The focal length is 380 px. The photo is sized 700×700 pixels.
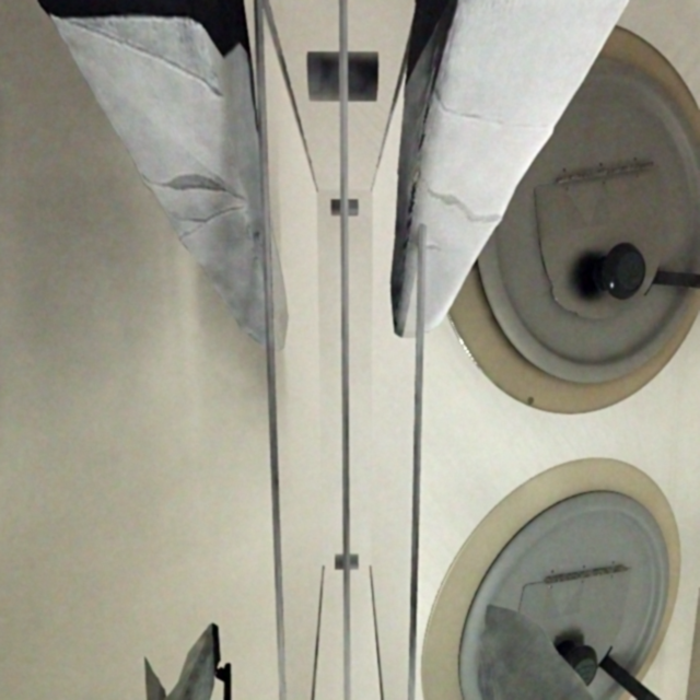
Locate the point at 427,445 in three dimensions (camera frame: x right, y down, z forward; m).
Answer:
(0.057, 0.071, 0.285)

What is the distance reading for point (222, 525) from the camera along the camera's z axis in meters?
0.24

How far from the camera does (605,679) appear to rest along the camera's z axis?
0.38 meters

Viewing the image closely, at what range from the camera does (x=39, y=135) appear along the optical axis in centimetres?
19.1

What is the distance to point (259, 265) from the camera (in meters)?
0.06

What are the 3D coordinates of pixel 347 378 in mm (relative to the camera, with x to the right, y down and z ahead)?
(0, 4, 54)

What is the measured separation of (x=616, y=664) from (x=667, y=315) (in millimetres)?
337

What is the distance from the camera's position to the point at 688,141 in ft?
1.05

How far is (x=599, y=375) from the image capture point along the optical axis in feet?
1.04

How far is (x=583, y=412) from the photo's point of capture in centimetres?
33.1

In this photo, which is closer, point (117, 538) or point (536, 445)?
point (117, 538)

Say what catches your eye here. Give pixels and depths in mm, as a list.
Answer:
- sign (312, 90): 49 mm
- black ladle handle (634, 686): 359 mm

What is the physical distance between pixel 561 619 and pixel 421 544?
0.580ft

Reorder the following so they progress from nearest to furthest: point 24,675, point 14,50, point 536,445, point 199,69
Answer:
1. point 199,69
2. point 14,50
3. point 24,675
4. point 536,445

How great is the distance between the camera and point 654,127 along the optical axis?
0.31 meters

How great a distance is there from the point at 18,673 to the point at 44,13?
34.9 centimetres

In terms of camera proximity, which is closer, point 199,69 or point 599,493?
point 199,69

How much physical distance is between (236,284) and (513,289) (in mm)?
270
